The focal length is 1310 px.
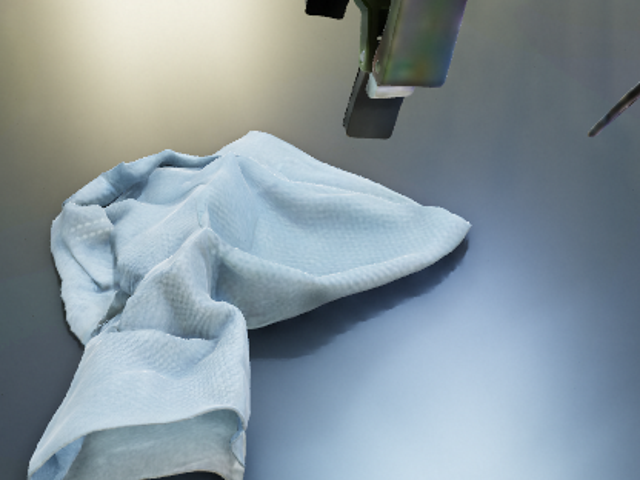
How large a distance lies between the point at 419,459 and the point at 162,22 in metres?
0.556

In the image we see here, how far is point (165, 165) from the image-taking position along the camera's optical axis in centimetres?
104.2

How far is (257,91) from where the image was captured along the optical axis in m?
1.142

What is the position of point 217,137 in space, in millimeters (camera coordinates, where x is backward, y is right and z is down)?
(-1093, -86, -86)

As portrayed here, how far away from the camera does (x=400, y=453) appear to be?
2.784ft

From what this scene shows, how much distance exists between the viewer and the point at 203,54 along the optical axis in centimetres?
118.6

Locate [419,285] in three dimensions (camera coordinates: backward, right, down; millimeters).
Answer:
(-962, 71, 32)

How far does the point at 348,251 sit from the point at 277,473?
0.205 m

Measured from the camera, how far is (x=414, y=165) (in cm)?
106.5

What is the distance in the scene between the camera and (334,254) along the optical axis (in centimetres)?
97.6

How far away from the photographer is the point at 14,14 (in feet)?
4.069

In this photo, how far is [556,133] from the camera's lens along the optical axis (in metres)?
1.097

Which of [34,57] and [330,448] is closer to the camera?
[330,448]

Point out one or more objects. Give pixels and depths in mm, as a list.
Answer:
- light blue cloth (262, 233): 969 mm

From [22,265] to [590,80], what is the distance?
0.515m

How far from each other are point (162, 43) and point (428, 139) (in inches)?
10.92
